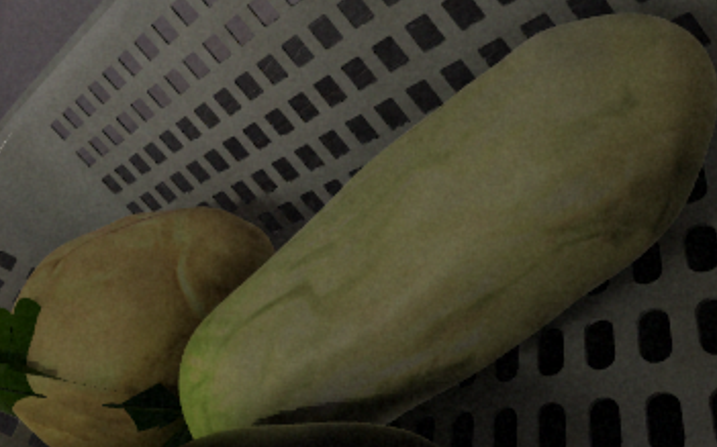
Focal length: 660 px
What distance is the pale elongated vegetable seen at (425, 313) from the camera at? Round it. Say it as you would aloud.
thirteen centimetres
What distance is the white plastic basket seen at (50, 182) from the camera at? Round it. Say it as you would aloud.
twenty-four centimetres
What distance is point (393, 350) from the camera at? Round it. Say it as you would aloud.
thirteen centimetres
